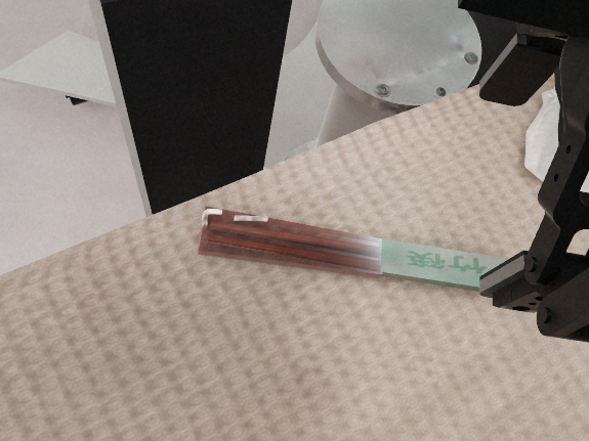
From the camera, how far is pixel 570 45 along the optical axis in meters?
0.18

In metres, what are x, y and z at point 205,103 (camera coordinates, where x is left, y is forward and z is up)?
(0.082, 0.537, 0.107)

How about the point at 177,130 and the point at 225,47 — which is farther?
the point at 177,130

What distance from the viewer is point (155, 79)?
0.48m

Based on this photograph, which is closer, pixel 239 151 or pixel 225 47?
pixel 225 47

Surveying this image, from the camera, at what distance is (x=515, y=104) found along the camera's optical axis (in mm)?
257

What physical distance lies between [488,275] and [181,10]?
12.13 inches

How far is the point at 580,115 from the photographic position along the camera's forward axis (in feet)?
0.51

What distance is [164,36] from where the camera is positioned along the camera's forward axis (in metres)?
0.44

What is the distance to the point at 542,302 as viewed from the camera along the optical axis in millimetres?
172

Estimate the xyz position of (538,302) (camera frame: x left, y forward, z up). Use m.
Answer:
(-0.085, 0.197, -0.029)

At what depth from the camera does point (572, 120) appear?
0.16 m

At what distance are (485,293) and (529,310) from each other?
1.7 cm

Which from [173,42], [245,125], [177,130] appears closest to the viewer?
[173,42]

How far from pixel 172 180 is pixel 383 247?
14.62 inches

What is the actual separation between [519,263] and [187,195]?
0.55 meters

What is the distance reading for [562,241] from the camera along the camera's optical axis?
0.17m
